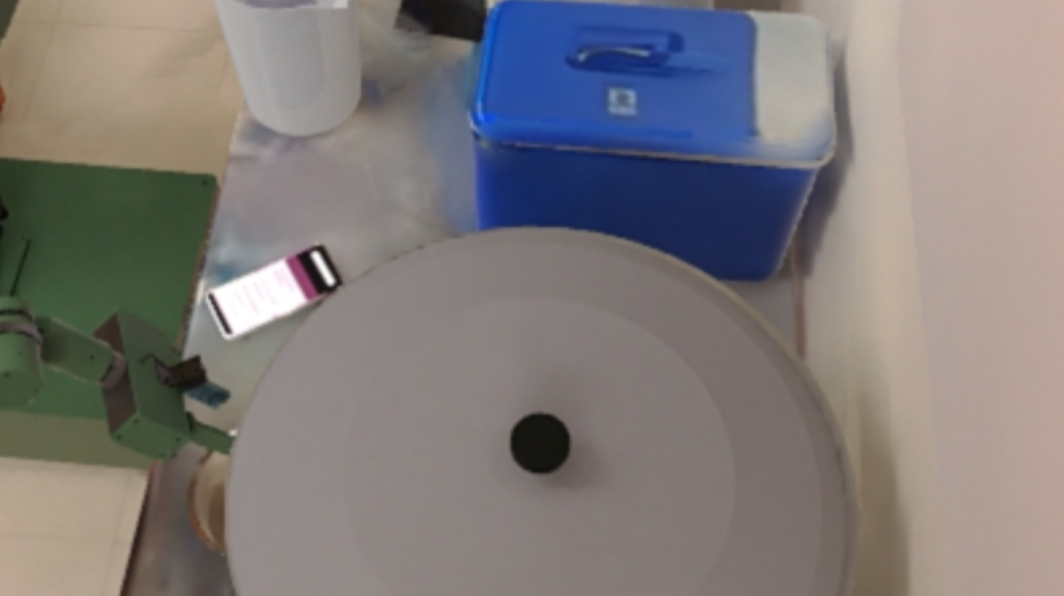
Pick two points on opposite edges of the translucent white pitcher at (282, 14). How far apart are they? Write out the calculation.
Actual span ≈ 17.0 cm
Endpoints: (219, 14), (357, 14)
Apparent span = 357 - 219 = 138 px
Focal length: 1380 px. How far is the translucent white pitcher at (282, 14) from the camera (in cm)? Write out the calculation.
Depth = focal length · actual span / apparent span = 1380 · 17.0 / 138 = 170.0 cm
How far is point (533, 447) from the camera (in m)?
1.09
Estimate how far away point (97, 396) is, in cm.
228.6
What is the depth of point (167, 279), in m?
2.42
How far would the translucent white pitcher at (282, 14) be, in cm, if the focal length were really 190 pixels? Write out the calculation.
Depth = focal length · actual span / apparent span = 190 · 17.0 / 138 = 23.4 cm
